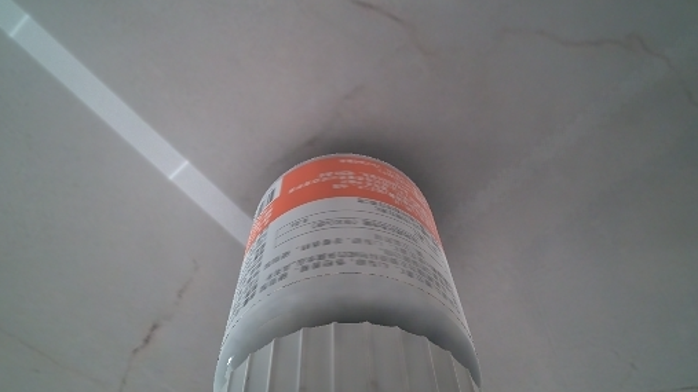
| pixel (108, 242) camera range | 6.6 inches |
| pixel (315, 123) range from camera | 6.0 inches |
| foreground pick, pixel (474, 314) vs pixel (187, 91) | pixel (187, 91) |
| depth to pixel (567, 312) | 6.8 inches |
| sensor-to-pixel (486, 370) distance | 7.1 inches |
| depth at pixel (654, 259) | 6.5 inches |
